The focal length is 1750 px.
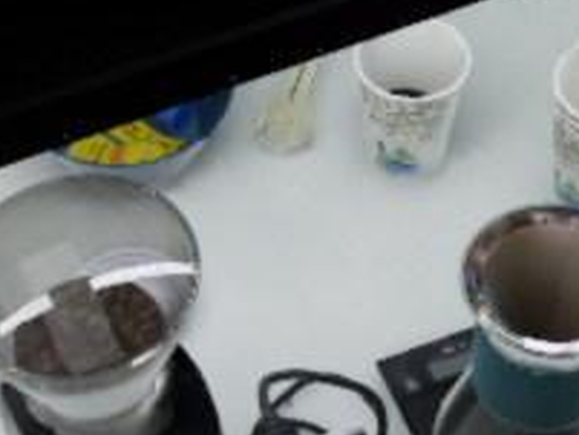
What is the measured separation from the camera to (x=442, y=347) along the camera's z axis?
51.02 inches

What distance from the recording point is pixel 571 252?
1.094 metres

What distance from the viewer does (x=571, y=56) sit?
1316mm

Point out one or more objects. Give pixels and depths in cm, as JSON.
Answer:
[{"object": "grinder hopper", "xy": [125, 263], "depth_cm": 93.8}, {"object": "black coffee grinder", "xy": [90, 430], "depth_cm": 100.4}]

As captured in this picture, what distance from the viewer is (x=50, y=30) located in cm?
59.8

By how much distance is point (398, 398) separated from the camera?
1269 millimetres

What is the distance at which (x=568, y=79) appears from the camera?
4.367ft
